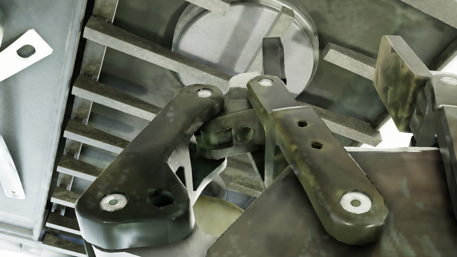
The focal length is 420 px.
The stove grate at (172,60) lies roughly 158 mm from the fingertips.
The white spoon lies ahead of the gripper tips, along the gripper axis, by 121 mm.
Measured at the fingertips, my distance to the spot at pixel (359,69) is 138 mm.
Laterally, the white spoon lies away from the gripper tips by 203 mm to the left.
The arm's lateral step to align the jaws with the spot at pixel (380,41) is 81 mm to the right.
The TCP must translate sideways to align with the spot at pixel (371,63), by 59 mm to the right.
